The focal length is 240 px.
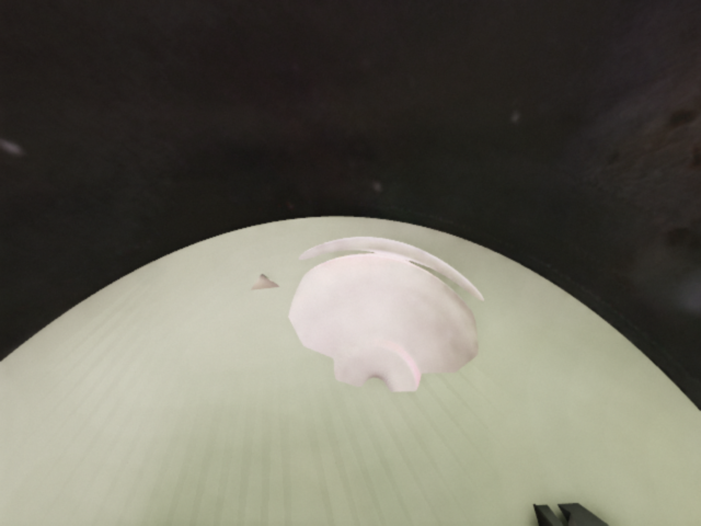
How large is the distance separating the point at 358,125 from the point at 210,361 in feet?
0.321

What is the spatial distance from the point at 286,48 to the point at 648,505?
0.176 meters

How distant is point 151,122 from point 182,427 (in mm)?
97

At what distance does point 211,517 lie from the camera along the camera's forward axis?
2.37 inches

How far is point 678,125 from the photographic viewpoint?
0.073 m

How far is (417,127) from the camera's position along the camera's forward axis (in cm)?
9.0

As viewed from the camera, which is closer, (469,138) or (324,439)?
(324,439)

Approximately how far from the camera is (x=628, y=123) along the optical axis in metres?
0.077

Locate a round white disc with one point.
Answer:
(363, 294)

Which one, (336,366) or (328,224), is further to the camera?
(328,224)

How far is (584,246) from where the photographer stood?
0.087 meters

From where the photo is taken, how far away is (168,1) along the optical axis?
0.232 feet

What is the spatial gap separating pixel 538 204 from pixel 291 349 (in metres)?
0.105

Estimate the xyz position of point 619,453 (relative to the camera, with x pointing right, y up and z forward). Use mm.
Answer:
(80, -57, 70)

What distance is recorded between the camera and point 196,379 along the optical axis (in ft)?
0.238

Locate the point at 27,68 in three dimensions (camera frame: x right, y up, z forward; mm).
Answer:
(-91, 55, 66)

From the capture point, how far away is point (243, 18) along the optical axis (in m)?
0.076
